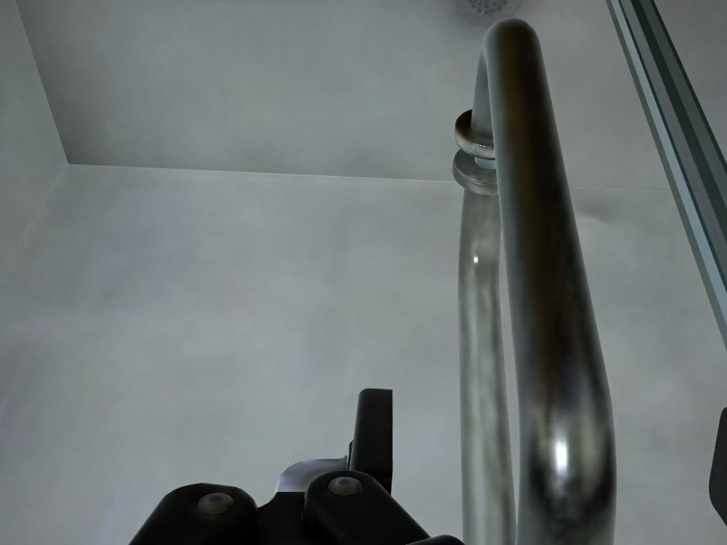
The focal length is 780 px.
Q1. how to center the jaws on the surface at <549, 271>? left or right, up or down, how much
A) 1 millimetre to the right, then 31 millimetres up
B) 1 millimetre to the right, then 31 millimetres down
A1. A

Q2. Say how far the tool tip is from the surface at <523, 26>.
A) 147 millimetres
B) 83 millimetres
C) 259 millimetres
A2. A

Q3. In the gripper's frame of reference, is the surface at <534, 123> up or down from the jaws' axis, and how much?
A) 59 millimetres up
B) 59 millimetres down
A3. A

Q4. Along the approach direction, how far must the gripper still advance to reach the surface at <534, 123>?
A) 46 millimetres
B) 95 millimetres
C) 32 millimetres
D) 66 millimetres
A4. D

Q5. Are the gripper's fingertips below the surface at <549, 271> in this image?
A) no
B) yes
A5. B

